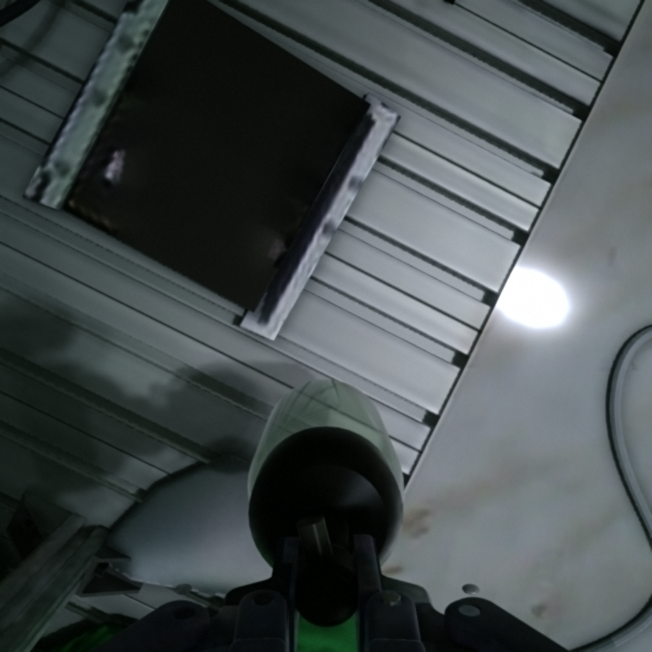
sensor-to-dark square panel at (176, 79) distance (cm): 36.5
nearer the camera, the pump bottle at (329, 459) or pixel (605, 282): pump bottle at (329, 459)
closest to lens, pixel (154, 638) or pixel (28, 382): pixel (154, 638)
depth at pixel (368, 307) (cm): 40.2
pixel (41, 484) camera depth (cm): 39.6
depth reading for pixel (110, 102) (cm): 36.7
3D dist the dark square panel at (176, 79) to the pump bottle at (329, 459) (cm): 27.0
